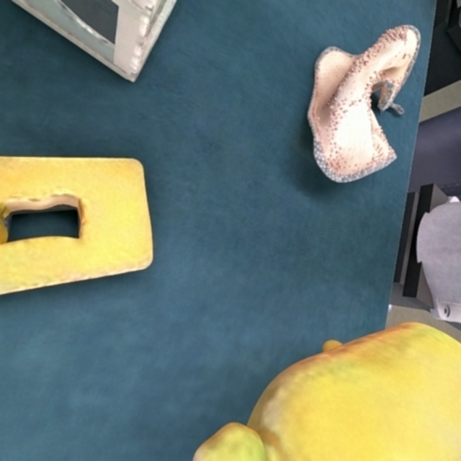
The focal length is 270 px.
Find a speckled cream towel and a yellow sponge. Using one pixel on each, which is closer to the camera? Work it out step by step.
Speckled cream towel: at (349, 112), depth ≈ 23.8 cm
Yellow sponge: at (102, 201), depth ≈ 16.0 cm
Depths: 16.0 < 23.8
Closer: yellow sponge
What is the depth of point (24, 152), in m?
0.170
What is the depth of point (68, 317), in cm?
17.4
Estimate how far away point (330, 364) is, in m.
0.142
